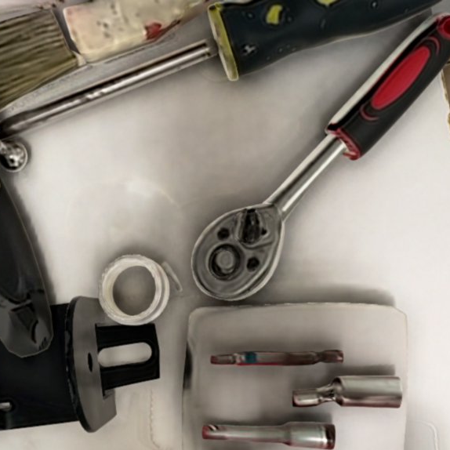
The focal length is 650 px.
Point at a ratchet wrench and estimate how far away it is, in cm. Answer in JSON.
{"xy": [252, 233], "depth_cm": 25.1}
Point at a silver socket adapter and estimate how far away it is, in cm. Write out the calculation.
Position in the image: (369, 390)
Opposite edges: (292, 391), (402, 391)
Size in pixels = 402 - 292 = 110 px
Actual size ≈ 3.9 cm
Distance = focal length × actual size / size in pixels = 650 × 3.9 / 110 = 23.0 cm
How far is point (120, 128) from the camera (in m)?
0.27
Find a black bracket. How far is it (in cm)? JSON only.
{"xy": [33, 399], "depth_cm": 27.0}
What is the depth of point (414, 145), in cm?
27.3
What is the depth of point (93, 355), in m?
0.24
